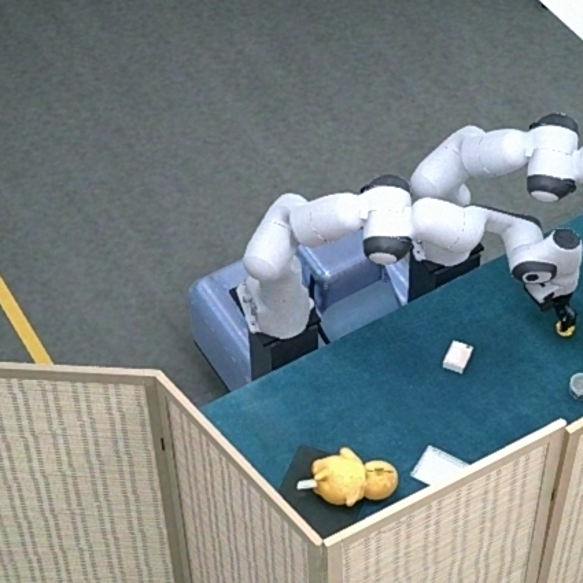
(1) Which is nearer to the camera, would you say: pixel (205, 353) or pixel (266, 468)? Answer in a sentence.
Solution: Looking at pixel (205, 353) and pixel (266, 468), the camera sits closer to pixel (266, 468).
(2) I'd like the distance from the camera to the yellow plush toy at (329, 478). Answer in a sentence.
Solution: Relative to the camera, the yellow plush toy at (329, 478) sits at a depth of 4.4 m.
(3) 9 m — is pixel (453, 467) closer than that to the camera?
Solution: yes
